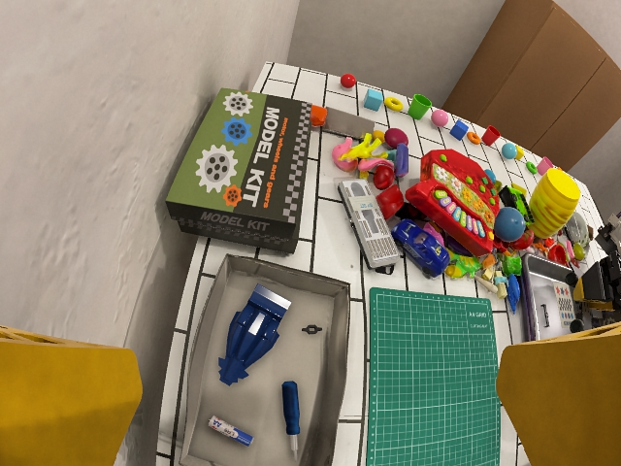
[request] Would you say the model kit box seen at (262,166) or the red toy piano seen at (456,178) is farther from the camera?
[A] the red toy piano
[B] the model kit box
[reply] [A]
[request] Would you say the blue car body shell seen at (246,340) or the blue toy car seen at (430,264) is farther from the camera?
[A] the blue car body shell
[B] the blue toy car
[reply] [B]
[request] Would you say the surface at (6,224) or the surface at (587,222) is farther from the camera?
[A] the surface at (6,224)
[B] the surface at (587,222)
[reply] [B]
[request] Would you say the surface at (461,150) or the surface at (299,463) is farther from the camera?
[A] the surface at (461,150)
[B] the surface at (299,463)
[reply] [A]
[request] Would you say the surface at (65,234) or the surface at (355,404) is farther from the camera?
[A] the surface at (65,234)
[B] the surface at (355,404)
[reply] [B]
[request] The surface at (204,291) closer than 5 in to the lens?
[A] No
[B] Yes
[reply] [A]
